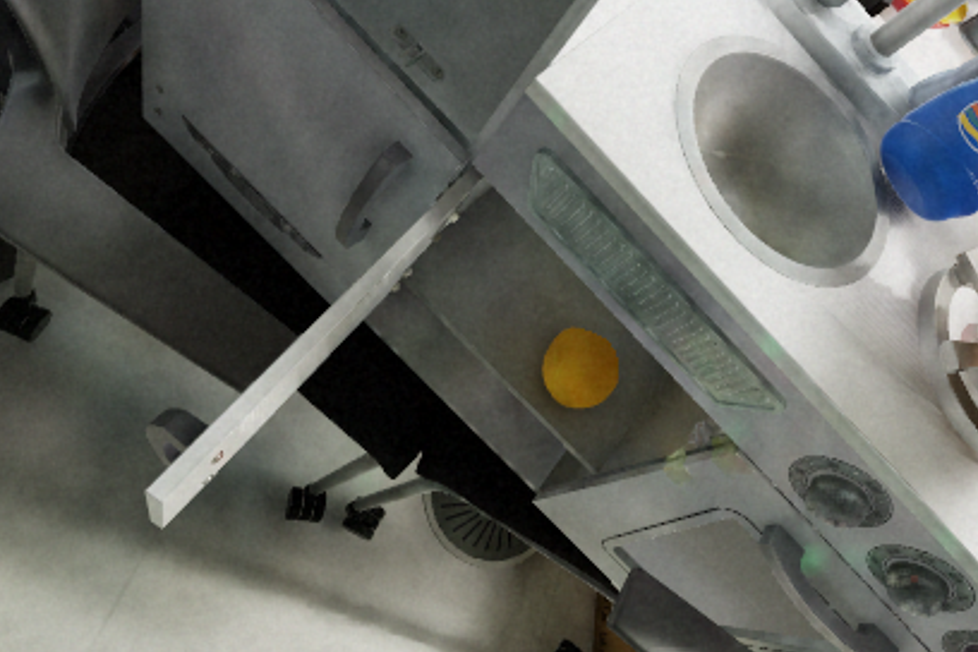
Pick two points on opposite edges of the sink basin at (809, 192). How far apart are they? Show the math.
Physical span ~ 16.3 cm
Edges: (703, 43), (860, 278)
Span in pixels = sqrt((860 - 703)**2 + (278 - 43)**2) = 283 px
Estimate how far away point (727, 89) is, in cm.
44.7
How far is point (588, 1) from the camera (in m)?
0.308
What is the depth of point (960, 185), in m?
0.411
